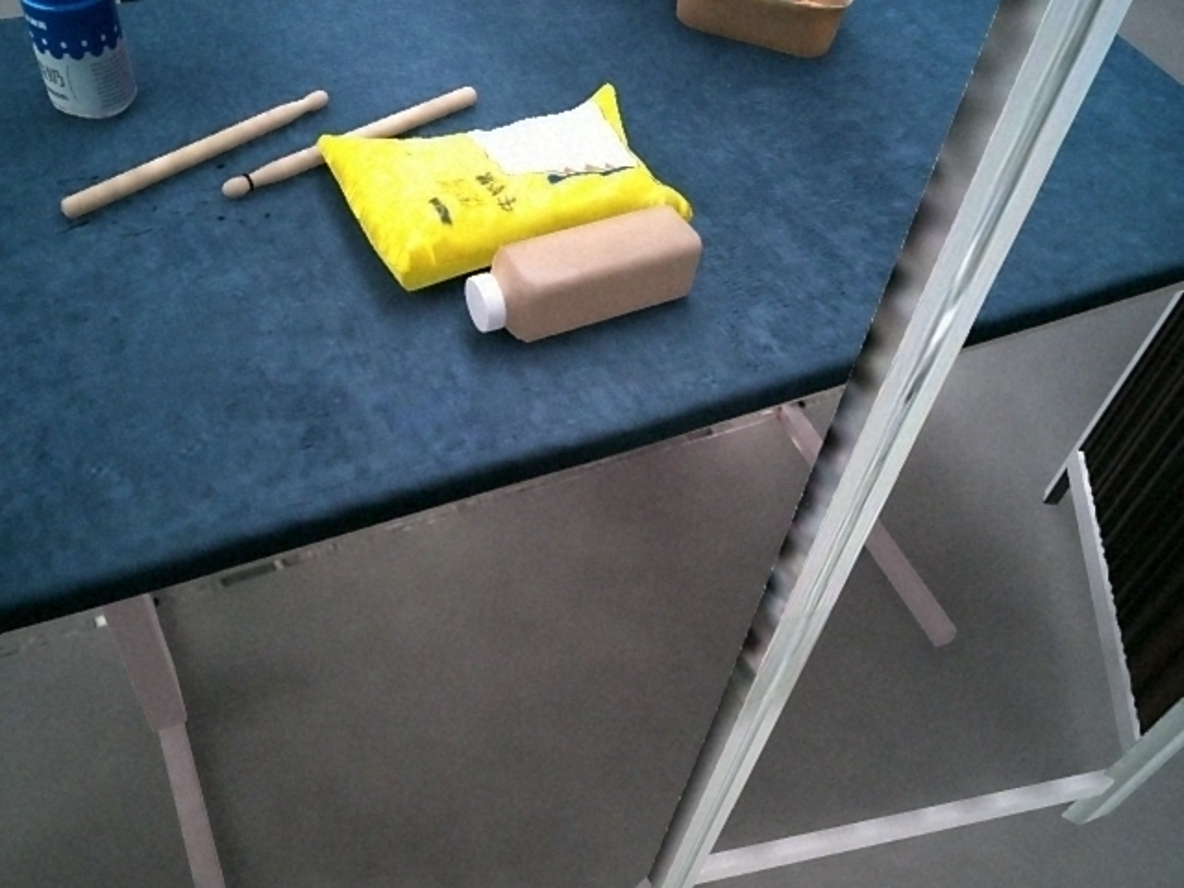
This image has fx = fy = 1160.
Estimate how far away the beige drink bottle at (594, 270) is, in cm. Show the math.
Physical size ≈ 14.9 cm
Opposite edges: (503, 297), (700, 240)
Size in pixels = √((700 − 503)² + (297 − 240)²) = 205 px
Distance = focal length × physical size ÷ size in pixels = 1160 × 14.9 ÷ 205 = 84.3 cm
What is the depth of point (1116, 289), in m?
0.934
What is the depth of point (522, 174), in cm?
84.3
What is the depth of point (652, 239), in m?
0.816
